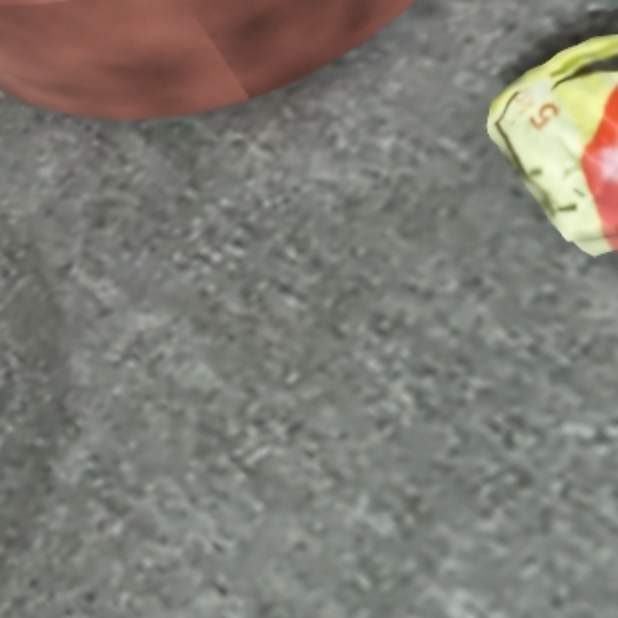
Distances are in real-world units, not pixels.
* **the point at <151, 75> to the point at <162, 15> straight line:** 0.03 meters
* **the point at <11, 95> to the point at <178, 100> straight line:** 0.06 meters
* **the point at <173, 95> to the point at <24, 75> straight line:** 0.04 meters
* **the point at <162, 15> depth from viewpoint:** 0.26 meters
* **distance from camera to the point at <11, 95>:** 0.32 meters
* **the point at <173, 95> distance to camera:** 0.29 meters
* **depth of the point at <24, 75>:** 0.29 meters
